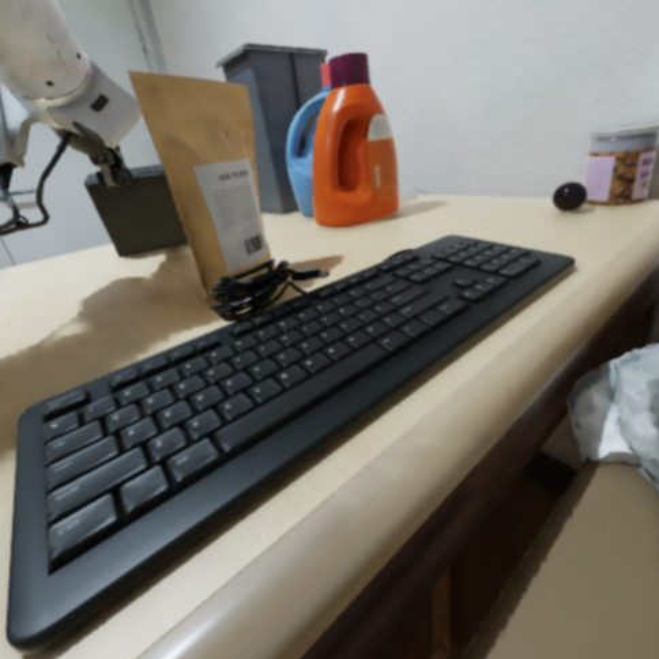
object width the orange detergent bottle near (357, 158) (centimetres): 15.7
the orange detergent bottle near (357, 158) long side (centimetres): 24.0
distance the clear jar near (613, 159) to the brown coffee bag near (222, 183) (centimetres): 57.4
